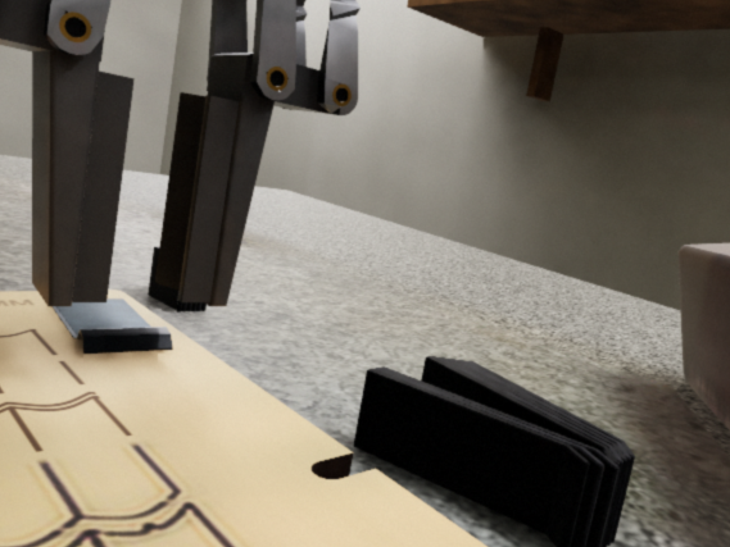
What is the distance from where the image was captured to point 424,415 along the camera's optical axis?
0.583 feet

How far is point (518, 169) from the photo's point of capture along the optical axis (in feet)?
4.200

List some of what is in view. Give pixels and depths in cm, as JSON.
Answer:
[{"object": "bent black strips", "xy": [421, 436], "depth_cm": 17.8}]

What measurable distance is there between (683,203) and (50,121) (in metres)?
1.052

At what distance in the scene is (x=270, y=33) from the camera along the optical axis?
0.520 ft

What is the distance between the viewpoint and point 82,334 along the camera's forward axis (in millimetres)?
183

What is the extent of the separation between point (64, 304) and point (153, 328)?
0.145 feet

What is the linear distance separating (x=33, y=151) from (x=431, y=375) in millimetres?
128

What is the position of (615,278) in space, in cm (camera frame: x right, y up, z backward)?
(44.7, -0.9, -110.5)

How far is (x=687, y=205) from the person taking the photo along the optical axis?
1003mm

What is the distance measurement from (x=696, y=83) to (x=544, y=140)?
30.4 cm

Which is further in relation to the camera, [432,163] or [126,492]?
[432,163]

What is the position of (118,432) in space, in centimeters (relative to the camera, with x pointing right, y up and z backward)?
(-5.2, -3.4, -14.1)

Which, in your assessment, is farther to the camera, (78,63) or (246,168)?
(246,168)

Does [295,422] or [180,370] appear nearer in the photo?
[295,422]

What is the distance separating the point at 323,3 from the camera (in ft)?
6.118

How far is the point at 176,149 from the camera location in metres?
0.178

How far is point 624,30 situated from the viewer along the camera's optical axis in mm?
1080
